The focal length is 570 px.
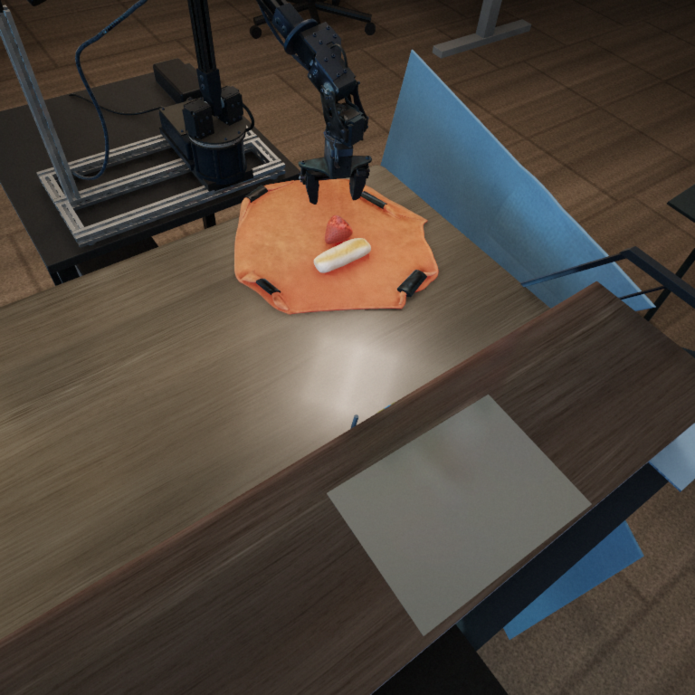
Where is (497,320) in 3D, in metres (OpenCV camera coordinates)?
(0.214, -0.038, 0.814)

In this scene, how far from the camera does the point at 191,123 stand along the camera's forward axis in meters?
0.90

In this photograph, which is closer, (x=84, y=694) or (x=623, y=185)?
(x=84, y=694)

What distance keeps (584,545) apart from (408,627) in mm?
284

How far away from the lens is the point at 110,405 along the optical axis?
692 mm

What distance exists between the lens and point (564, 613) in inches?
51.31

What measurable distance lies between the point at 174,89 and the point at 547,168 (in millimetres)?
1688

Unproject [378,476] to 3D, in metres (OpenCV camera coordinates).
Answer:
(0.030, 0.126, 0.556)

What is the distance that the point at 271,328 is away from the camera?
0.78 metres

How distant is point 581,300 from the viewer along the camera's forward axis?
0.72m

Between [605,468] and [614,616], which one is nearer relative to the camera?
[605,468]

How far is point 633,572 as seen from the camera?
1369 mm

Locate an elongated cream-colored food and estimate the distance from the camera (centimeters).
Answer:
(354,245), 85.3 centimeters

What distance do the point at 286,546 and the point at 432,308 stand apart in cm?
42.7

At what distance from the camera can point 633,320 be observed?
27.61 inches

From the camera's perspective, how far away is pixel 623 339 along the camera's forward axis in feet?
2.24

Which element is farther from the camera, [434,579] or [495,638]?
[495,638]

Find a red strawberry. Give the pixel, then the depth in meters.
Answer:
[337,223], 0.859 meters

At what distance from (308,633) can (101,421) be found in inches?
14.35
